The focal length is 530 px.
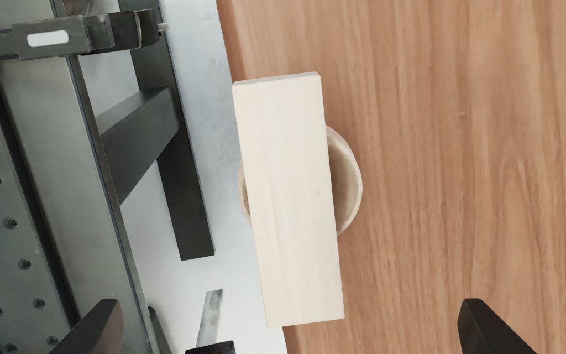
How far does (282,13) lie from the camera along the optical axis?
0.817 ft

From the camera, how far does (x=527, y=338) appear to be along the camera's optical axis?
30.2cm

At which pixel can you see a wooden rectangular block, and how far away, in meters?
(273,142), 0.176 meters

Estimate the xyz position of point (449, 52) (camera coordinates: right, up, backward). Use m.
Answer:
(0.081, 0.060, -0.257)

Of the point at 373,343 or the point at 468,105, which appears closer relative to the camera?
the point at 468,105

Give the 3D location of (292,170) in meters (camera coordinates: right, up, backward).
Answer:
(0.003, 0.002, -0.179)

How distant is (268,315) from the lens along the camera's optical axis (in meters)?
0.19

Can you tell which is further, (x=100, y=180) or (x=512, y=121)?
(x=100, y=180)

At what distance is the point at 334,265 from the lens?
0.19 m

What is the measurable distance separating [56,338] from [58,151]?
11.6 centimetres

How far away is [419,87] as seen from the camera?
0.856 ft

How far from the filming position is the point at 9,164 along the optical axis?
0.930ft

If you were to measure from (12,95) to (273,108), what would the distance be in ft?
0.60

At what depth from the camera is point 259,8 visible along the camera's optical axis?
24.8cm

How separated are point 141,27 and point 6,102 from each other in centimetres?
9.6

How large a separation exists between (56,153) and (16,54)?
0.194 feet

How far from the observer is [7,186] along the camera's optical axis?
11.29 inches

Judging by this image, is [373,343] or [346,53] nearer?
[346,53]
